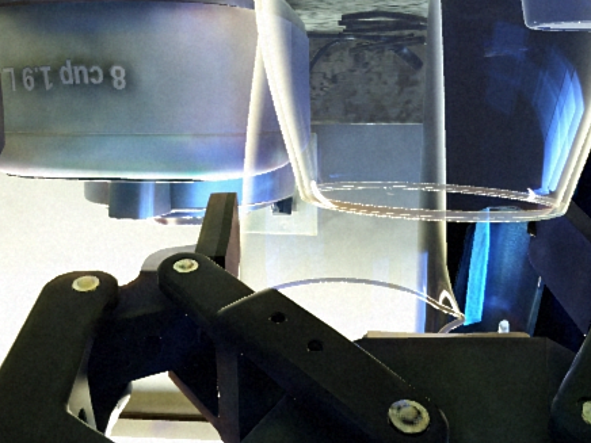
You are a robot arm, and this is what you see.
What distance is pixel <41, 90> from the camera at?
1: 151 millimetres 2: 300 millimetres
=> 2
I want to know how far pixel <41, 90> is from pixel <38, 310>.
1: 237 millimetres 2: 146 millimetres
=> 1
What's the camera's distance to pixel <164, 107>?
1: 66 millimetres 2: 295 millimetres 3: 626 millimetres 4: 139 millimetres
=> 2
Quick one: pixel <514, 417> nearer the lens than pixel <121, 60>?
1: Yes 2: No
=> 1
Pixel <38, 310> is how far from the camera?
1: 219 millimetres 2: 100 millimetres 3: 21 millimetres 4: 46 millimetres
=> 2
